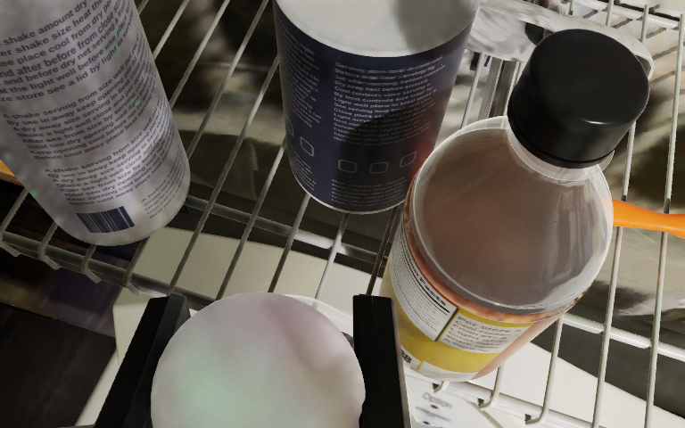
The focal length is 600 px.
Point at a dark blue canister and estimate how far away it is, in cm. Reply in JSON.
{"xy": [375, 152], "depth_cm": 27.6}
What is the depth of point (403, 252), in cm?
21.3
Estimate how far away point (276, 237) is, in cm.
112.8
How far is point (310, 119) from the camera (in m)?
0.268
